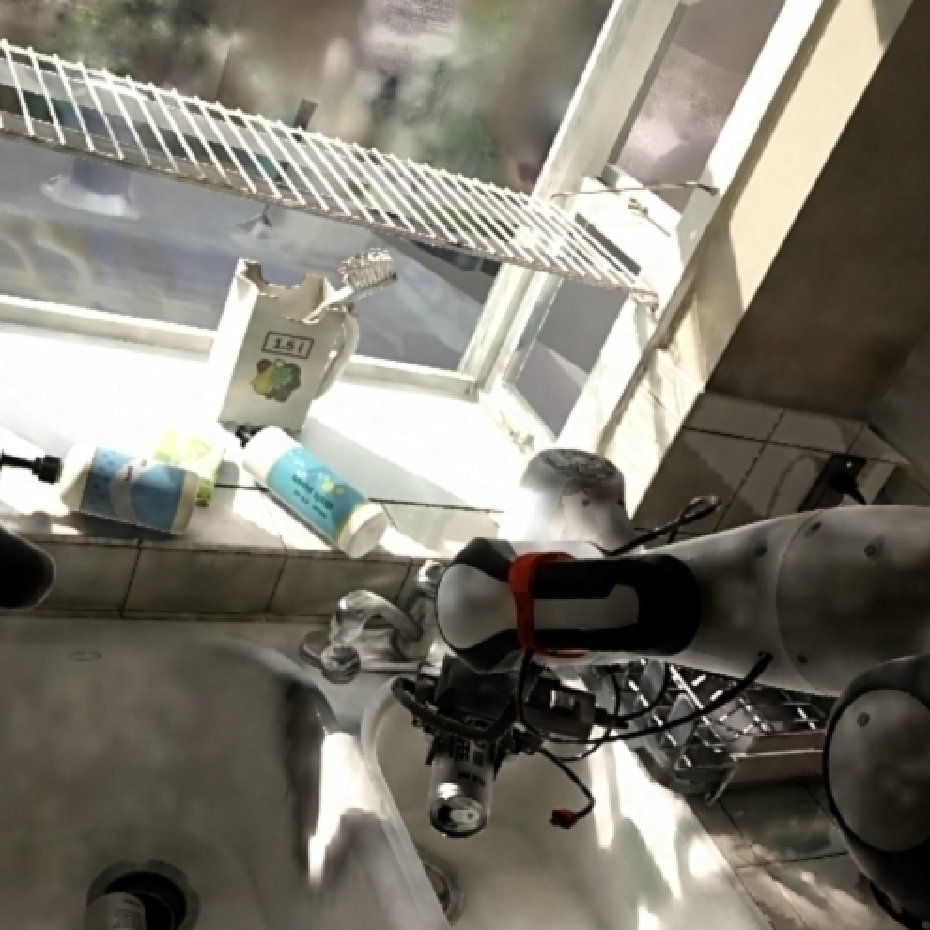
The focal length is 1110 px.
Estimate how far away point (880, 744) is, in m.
0.471
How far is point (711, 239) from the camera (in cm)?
133.8
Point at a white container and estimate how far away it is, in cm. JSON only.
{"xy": [284, 378], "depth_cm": 134.3}
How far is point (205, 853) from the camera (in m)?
1.236
